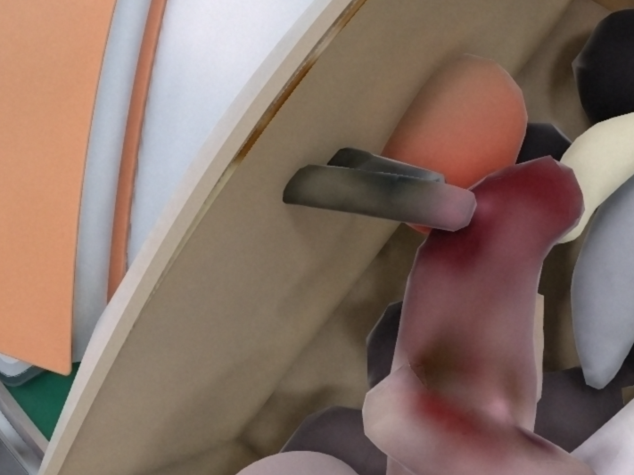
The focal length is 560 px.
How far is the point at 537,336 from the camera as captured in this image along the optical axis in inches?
5.39

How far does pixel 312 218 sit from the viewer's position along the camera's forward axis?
14.8 cm

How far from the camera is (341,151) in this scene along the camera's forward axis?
0.134m

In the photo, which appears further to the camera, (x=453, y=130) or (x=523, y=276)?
(x=453, y=130)

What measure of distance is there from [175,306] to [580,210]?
97 millimetres

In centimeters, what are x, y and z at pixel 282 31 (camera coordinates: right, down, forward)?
(-1.7, -8.8, 22.9)

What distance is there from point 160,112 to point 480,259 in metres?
0.182

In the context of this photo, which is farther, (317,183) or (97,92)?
(97,92)

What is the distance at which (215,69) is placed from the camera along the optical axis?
9.44 inches

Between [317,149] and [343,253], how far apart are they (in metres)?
0.061

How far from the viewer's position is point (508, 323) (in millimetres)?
114

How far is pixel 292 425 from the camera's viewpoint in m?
0.217

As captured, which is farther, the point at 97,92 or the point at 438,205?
the point at 97,92

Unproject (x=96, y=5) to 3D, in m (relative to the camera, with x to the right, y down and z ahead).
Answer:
(-0.103, -0.102, 0.226)

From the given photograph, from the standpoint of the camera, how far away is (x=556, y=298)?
185mm

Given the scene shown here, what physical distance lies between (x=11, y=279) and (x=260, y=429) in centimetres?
13.4

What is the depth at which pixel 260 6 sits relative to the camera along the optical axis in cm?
23.4
